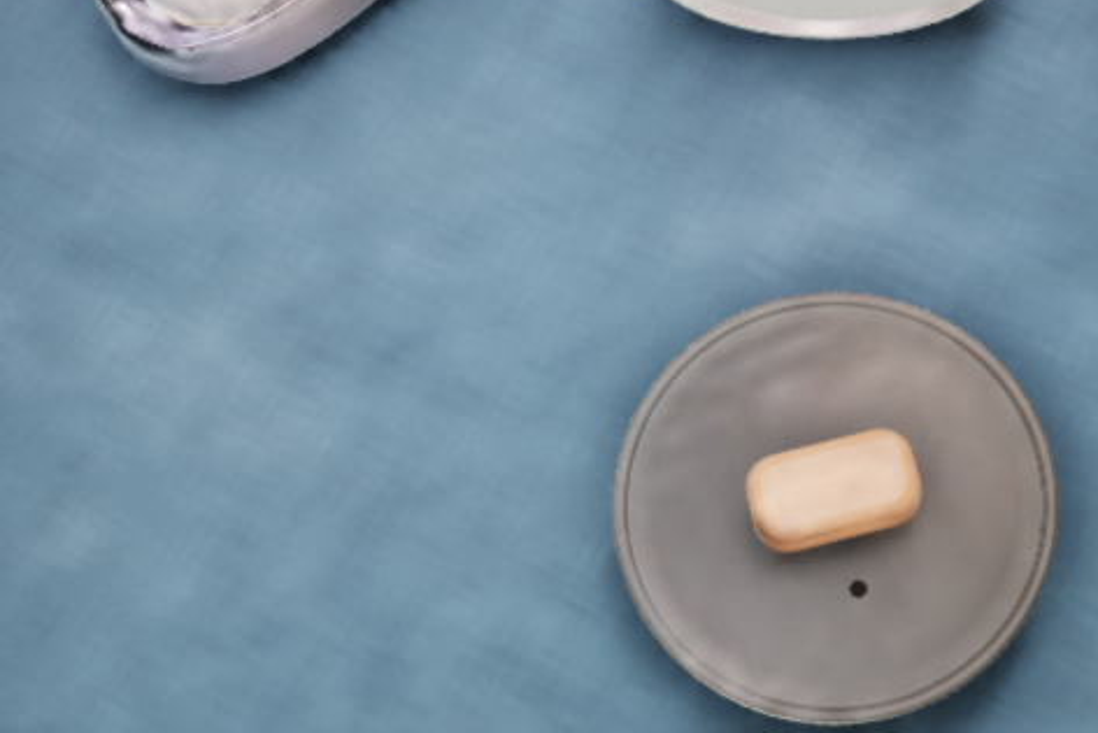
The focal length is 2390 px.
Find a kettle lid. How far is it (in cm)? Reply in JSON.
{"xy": [859, 582], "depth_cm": 30.7}
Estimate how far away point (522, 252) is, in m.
0.34
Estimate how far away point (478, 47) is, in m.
0.35
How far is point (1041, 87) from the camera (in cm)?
34.6
